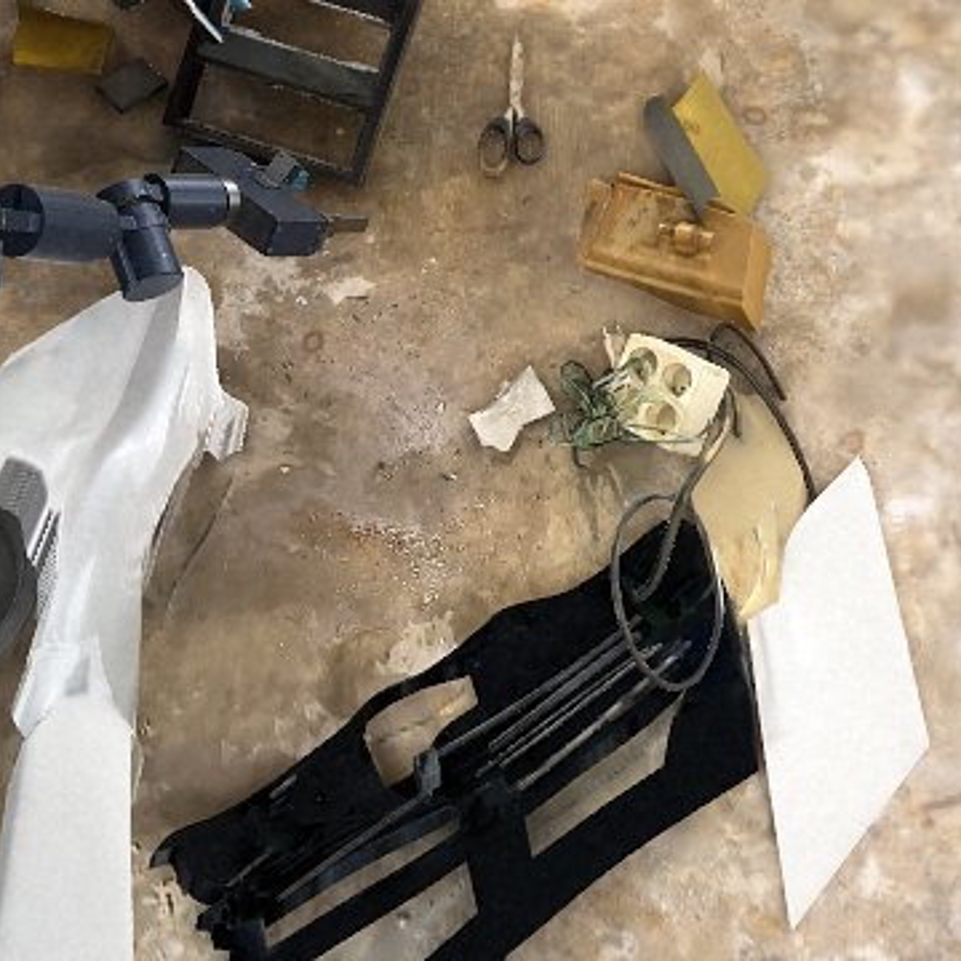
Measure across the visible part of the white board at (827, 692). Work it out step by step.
True size ~ 15.9 cm
Edges: (758, 702), (915, 680)
Size in the image = sqrt((915 - 758)**2 + (702 - 680)**2) = 159 px
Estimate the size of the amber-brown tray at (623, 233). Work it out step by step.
True size ~ 20.9 cm
Edges: (582, 217), (768, 276)
Size in the image = sqrt((768 - 582)**2 + (276 - 217)**2) = 195 px
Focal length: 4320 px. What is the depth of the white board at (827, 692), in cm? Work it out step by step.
Distance from the camera = focal length * true size / size in the image = 4320 * 15.9 / 159 = 432.0 cm
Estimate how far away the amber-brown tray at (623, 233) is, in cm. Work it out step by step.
Distance from the camera = focal length * true size / size in the image = 4320 * 20.9 / 195 = 463.0 cm
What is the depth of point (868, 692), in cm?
431.8
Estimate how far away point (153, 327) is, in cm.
436.5
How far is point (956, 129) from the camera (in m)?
4.601
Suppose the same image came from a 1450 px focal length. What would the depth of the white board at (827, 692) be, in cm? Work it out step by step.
Distance from the camera = focal length * true size / size in the image = 1450 * 15.9 / 159 = 145.0 cm
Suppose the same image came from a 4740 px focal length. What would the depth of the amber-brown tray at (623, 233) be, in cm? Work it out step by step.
Distance from the camera = focal length * true size / size in the image = 4740 * 20.9 / 195 = 508.0 cm
